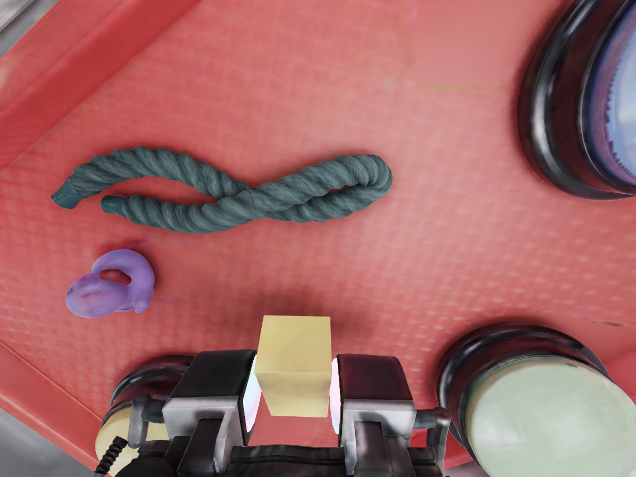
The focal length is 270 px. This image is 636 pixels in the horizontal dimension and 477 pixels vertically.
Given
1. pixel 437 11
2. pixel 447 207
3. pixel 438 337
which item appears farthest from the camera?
pixel 438 337

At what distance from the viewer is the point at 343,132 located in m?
0.118

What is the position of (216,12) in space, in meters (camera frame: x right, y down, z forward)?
(-0.038, -0.086, 0.103)

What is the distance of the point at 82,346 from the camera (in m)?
0.161

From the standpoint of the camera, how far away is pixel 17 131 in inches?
4.38

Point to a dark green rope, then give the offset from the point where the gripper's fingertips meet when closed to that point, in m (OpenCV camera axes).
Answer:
[322, 205], offset (0.012, -0.074, -0.017)

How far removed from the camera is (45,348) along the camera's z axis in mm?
162

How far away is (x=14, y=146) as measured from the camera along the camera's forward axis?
117 millimetres

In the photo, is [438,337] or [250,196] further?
[438,337]

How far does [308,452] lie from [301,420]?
0.106 m

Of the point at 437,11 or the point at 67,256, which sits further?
the point at 67,256

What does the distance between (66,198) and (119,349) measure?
0.097 metres

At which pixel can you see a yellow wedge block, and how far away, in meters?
(284, 348), 0.114 meters

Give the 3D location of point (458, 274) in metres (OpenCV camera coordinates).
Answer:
(0.074, 0.019, 0.143)

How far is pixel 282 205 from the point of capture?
0.109 metres

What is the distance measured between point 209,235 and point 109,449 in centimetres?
9.1

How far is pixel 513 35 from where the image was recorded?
10.6 cm

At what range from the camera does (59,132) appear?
11.9cm

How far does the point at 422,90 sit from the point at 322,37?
4.5 centimetres
